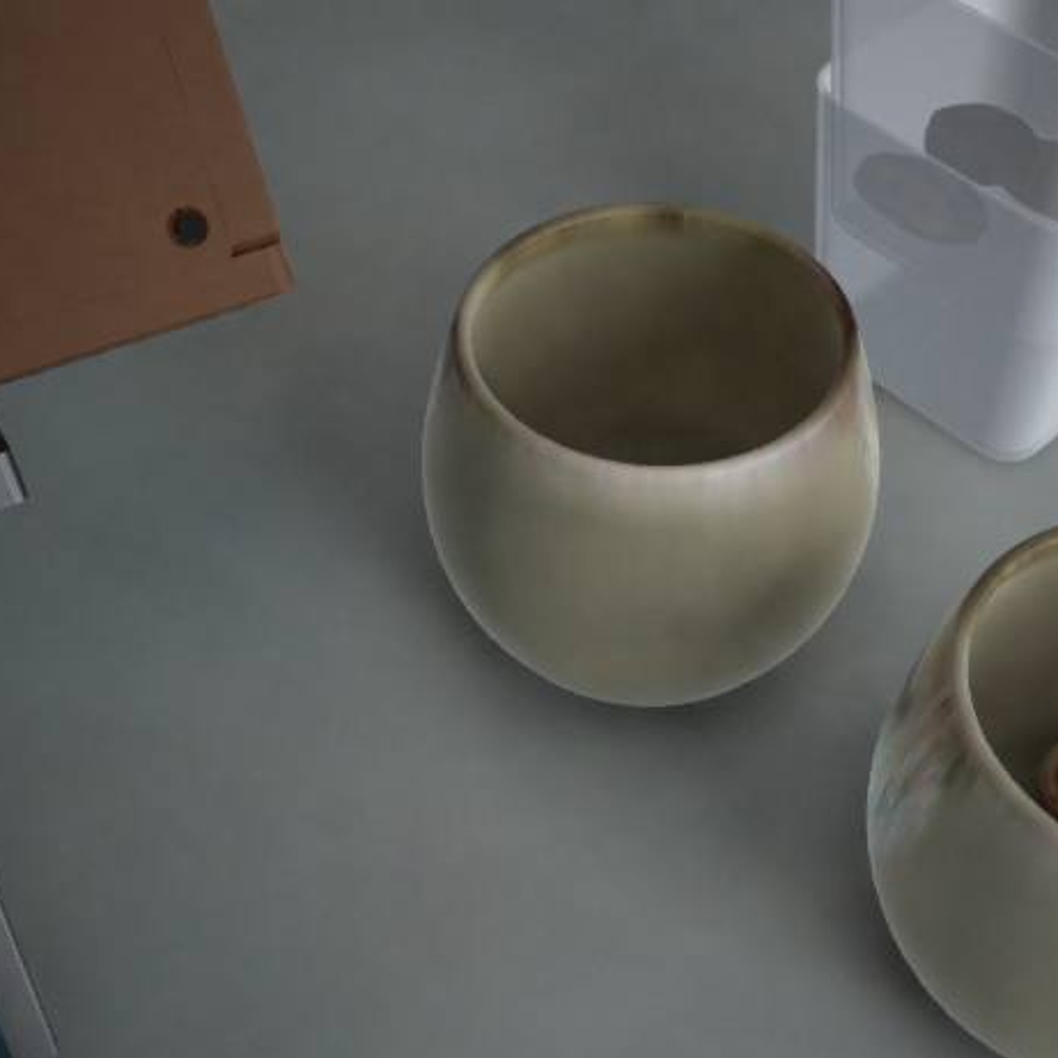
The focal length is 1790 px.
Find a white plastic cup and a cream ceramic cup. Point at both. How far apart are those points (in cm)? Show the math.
White plastic cup: pixel (974, 340), depth ≈ 33.3 cm
Cream ceramic cup: pixel (696, 384), depth ≈ 33.8 cm
Offset across the image ≈ 5.2 cm
Depth offset = 33.8 - 33.3 = 0.5 cm
Straight-line distance = √(offset across the image² + depth offset²) = √(5.2² + 0.5²) = 5.2 cm
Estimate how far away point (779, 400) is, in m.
0.332
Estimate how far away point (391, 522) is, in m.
0.335
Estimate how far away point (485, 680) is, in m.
0.313
